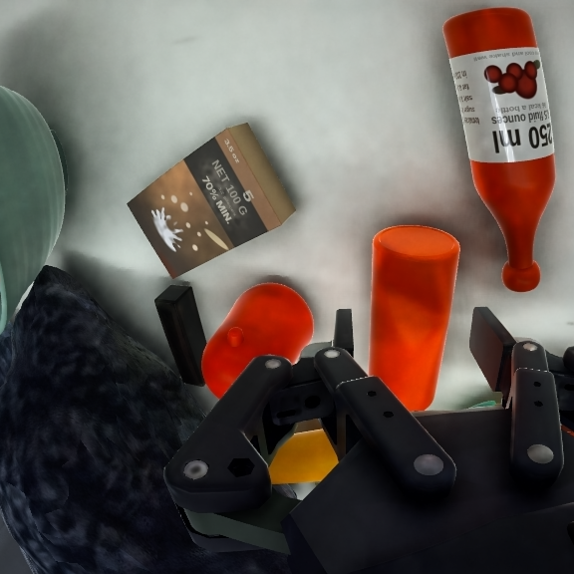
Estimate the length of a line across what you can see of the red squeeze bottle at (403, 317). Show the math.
Actual size: about 3.4 cm
Edges: (370, 316), (449, 320)
Size in the image = sqrt((449 - 370)^2 + (320 - 316)^2) = 79 px
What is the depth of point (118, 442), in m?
0.162
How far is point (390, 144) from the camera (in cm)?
15.2
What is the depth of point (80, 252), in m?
0.231
